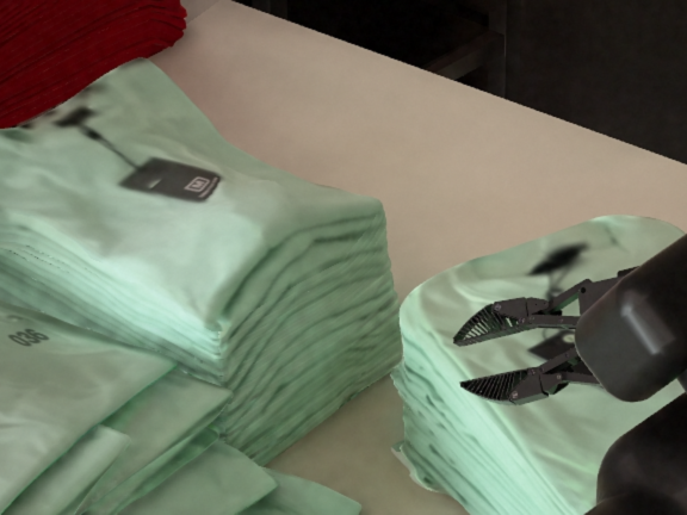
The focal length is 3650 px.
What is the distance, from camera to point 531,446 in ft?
10.620

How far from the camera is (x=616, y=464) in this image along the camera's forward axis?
8.423 ft

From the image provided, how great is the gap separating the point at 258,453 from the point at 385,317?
208mm

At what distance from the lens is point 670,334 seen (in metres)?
2.548

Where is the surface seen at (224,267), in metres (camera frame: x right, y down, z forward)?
(-0.109, 0.009, 3.360)

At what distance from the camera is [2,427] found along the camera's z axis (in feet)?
10.610

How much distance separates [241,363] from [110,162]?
0.825 ft

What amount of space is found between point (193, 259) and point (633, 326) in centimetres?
88.2

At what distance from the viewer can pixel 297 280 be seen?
11.119 feet

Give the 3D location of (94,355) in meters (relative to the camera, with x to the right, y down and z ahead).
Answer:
(-0.228, 0.090, 3.348)

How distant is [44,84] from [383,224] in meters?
0.665

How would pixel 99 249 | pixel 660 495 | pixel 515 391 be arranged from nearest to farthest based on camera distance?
pixel 660 495 → pixel 515 391 → pixel 99 249

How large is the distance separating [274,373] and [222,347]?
9.3cm

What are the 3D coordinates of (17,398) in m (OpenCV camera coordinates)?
(-0.292, 0.127, 3.274)

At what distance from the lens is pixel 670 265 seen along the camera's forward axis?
256.9 cm

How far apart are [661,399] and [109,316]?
525 millimetres

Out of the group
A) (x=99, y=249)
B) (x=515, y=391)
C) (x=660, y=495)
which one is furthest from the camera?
(x=99, y=249)

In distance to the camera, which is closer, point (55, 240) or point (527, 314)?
point (527, 314)

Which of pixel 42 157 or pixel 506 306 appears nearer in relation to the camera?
pixel 506 306

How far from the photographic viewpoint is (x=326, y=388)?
11.474 feet

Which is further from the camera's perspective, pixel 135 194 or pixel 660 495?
pixel 135 194

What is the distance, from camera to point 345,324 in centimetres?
348.6

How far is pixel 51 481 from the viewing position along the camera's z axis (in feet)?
10.538
